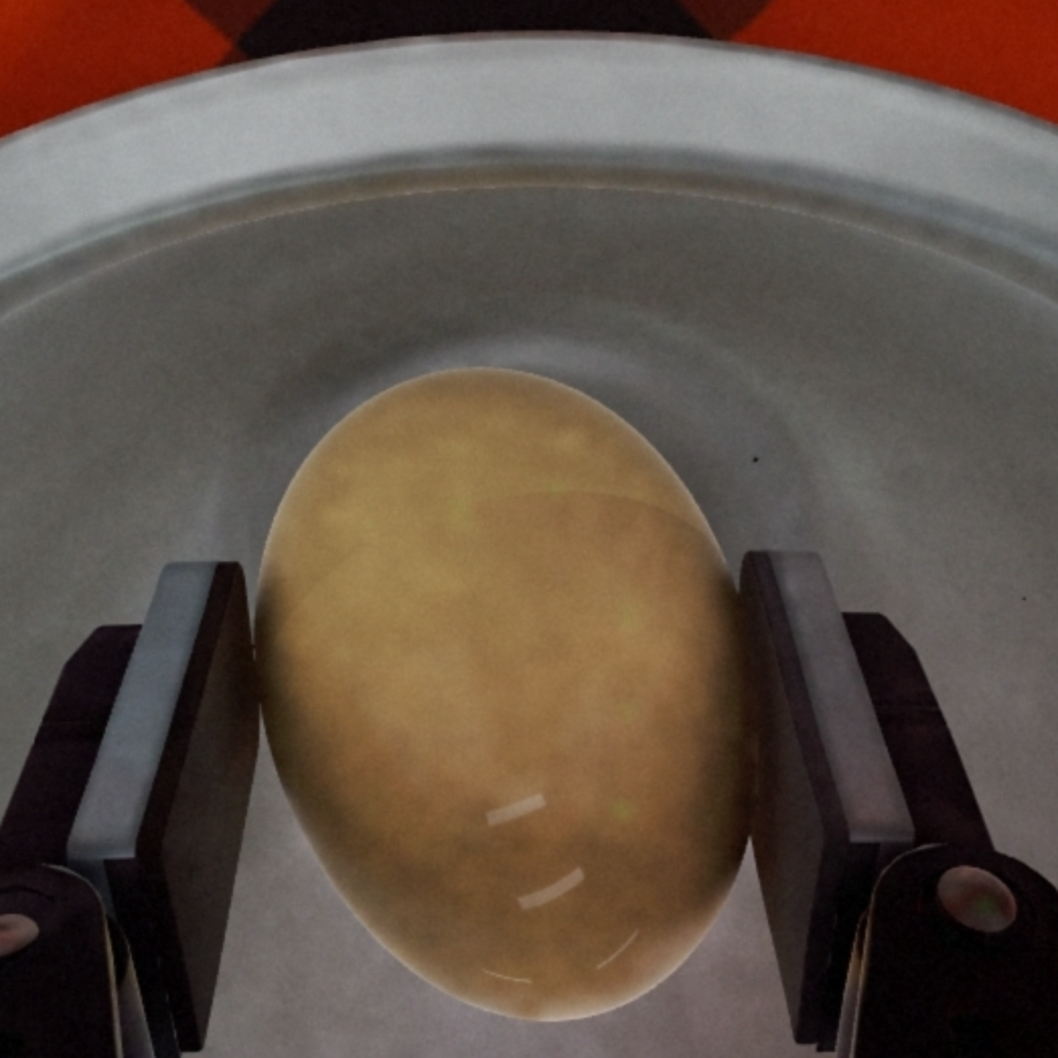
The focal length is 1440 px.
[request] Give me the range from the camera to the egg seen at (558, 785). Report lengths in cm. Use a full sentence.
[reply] In this image, the depth of the egg seen at (558, 785) is roughly 10.5 cm.
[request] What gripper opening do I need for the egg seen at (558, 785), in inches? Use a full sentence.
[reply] In reality, the egg seen at (558, 785) is 1.6 in wide.
